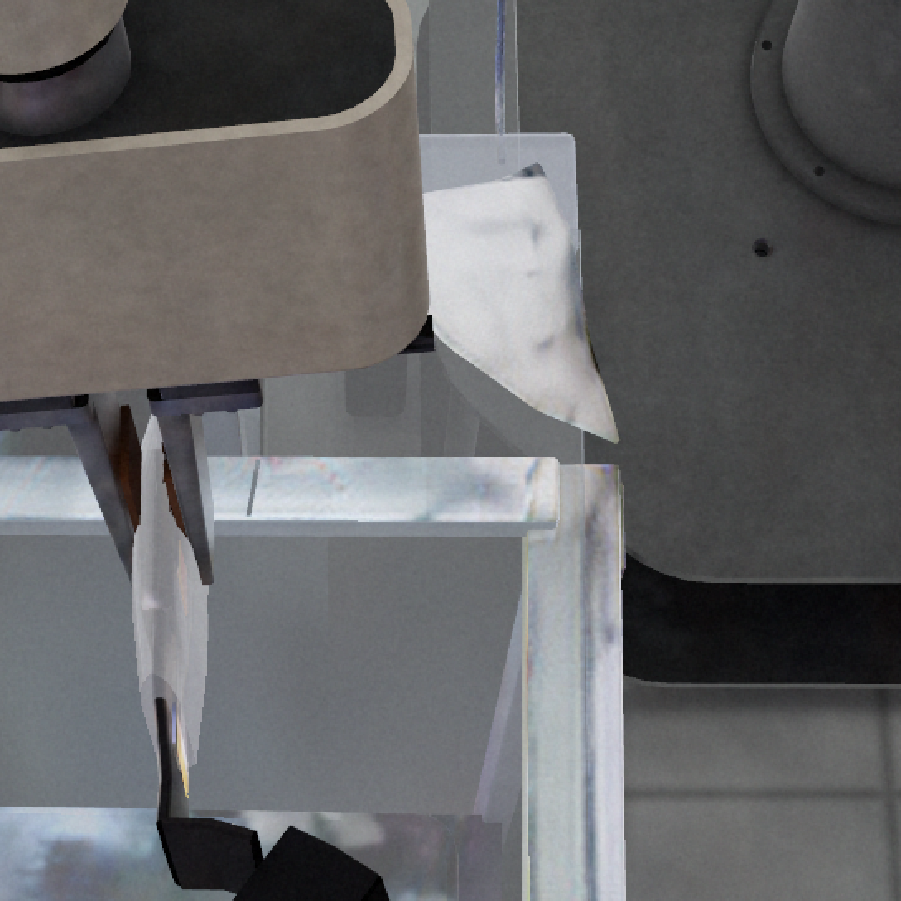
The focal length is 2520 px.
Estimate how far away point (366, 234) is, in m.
0.540
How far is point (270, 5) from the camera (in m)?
0.531
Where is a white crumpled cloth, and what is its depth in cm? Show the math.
Location: (535, 322)
Edges: (437, 335), (582, 301)
Apparent size = √((582 - 437)² + (335 - 301)²) = 149 px
True size ≈ 5.2 cm
Distance from the camera = focal length × true size / apparent size = 2520 × 5.2 / 149 = 87.9 cm
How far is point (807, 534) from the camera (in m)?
1.434
